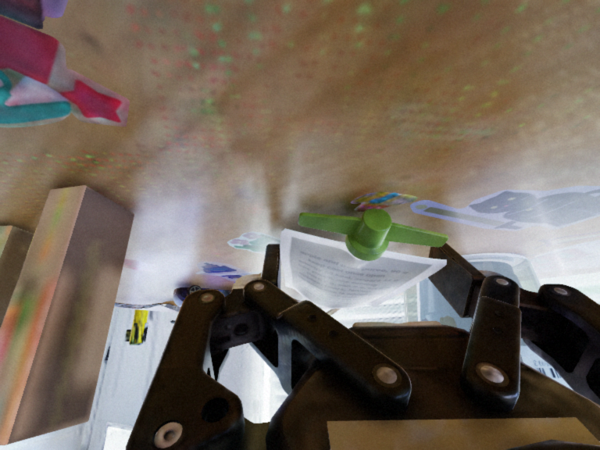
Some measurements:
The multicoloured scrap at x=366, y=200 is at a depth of eleven centimetres.
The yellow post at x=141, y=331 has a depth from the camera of one hundred thirty-nine centimetres.
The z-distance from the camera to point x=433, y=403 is seven centimetres.
